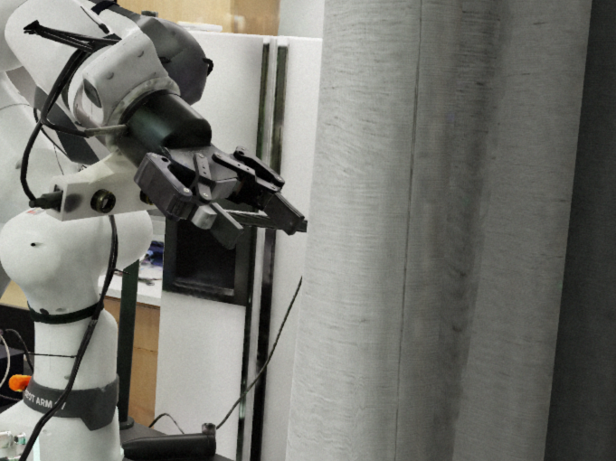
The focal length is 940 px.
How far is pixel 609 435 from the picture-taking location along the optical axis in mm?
1145

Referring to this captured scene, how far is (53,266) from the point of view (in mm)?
1148

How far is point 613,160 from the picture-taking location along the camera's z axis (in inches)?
43.50

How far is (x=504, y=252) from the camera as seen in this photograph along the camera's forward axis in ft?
3.681

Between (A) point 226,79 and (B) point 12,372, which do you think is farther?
(A) point 226,79

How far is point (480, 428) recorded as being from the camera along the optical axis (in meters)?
1.161

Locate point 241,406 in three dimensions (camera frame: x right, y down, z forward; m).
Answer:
(-0.187, 0.497, 2.649)

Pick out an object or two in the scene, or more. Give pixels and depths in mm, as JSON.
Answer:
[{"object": "black cylinder", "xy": [146, 452], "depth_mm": 1488}]

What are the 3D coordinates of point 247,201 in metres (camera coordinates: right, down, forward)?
(-0.056, -0.027, 0.857)

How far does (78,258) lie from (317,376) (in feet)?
1.760

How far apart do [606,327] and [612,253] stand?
3.58 inches

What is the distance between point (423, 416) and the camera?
2.380 ft

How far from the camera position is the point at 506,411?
113.3cm

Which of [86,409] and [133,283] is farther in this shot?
[133,283]

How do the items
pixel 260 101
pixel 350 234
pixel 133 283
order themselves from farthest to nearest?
pixel 260 101 > pixel 133 283 > pixel 350 234

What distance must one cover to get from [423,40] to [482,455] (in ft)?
2.150

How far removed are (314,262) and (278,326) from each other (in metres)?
1.867

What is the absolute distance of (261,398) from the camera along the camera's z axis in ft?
8.589
